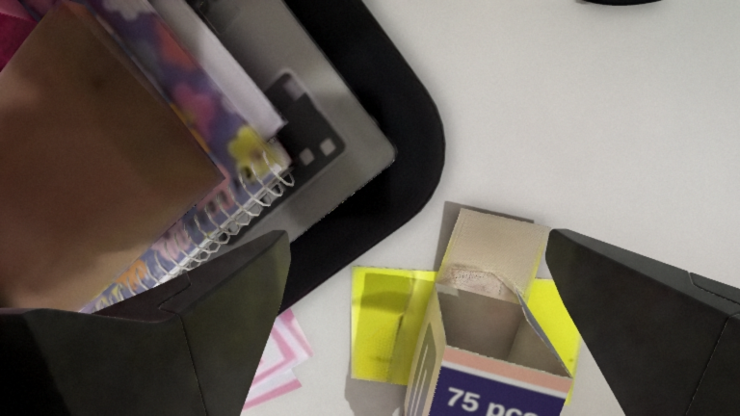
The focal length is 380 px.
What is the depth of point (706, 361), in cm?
6.1
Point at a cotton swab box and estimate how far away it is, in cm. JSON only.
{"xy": [481, 317], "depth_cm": 21.1}
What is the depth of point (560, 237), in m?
0.101
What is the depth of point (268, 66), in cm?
17.5
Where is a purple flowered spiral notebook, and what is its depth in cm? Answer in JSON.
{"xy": [225, 97], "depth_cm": 15.9}
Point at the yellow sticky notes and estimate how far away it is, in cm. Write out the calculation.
Location: (381, 300)
Endpoints: (351, 323), (421, 328)
Size in pixels = √((421 - 351)² + (328 - 323)²) = 70 px
Physical size ≈ 4.1 cm
Depth = focal length × physical size / size in pixels = 380 × 4.1 / 70 = 22.3 cm
